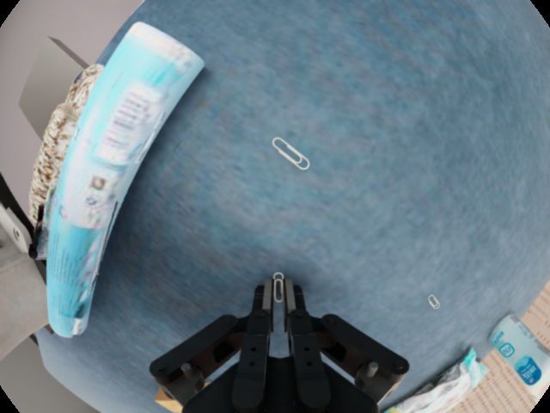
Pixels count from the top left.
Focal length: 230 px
**Question:** Check whether the distance from the camera to the blue cylinder at (119, 139) exceeds 5 cm.
**Answer:** yep

**Question:** Which one is more distant from the lens: the surface at (38, 147) or the surface at (26, 268)?
**Answer:** the surface at (38, 147)

**Question:** Of the surface at (163, 394) and the surface at (32, 191), which is a longer way from the camera?
**Answer:** the surface at (163, 394)

**Question:** From where this photo was taken, how far away is the surface at (78, 312) (centimetres)?
**Answer:** 14.0 cm

**Question:** Would you say the surface at (240, 393) lies more than 5 cm from where the camera is?
**Answer:** yep

**Question:** i need the depth for the surface at (234, 329)
I need it in centimetres.
**Answer:** 11.2 cm

